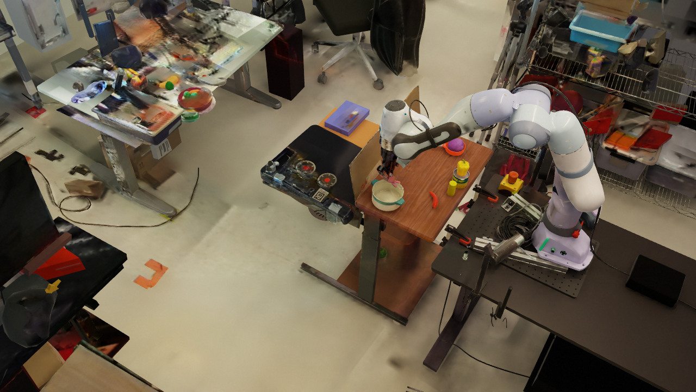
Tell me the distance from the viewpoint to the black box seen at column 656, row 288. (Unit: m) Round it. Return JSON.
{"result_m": 2.1}
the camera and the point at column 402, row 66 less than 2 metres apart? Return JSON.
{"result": false}
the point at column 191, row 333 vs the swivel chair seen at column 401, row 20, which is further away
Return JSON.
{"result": "swivel chair seen at column 401, row 20"}
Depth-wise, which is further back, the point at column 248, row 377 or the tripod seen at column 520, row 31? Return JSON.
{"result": "tripod seen at column 520, row 31"}
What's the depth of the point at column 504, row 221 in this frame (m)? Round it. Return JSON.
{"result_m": 2.3}
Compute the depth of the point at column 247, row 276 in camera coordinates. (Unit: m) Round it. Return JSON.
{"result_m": 3.0}
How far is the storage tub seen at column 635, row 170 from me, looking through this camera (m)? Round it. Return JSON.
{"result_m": 3.3}
